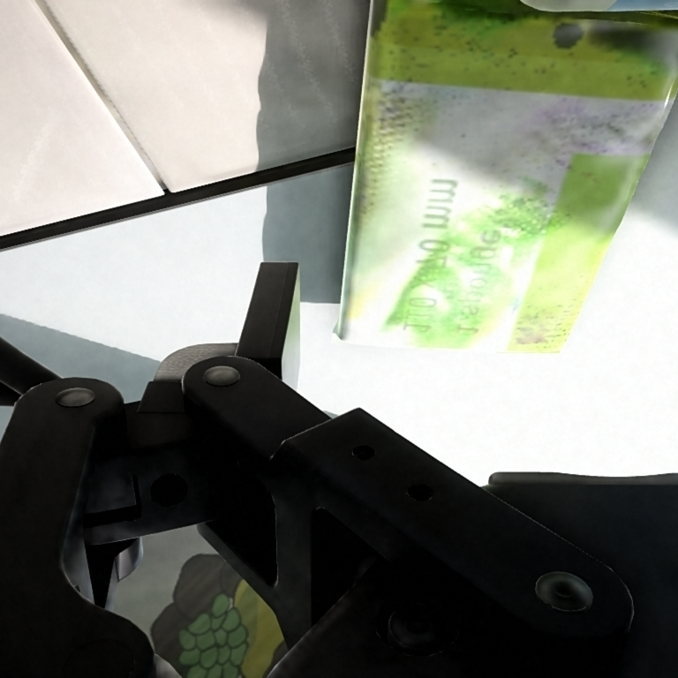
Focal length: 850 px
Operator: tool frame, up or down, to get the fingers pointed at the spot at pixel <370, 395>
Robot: Down.
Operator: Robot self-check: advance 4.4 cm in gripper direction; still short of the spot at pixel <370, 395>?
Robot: Yes.
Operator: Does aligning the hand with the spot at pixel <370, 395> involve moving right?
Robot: No.
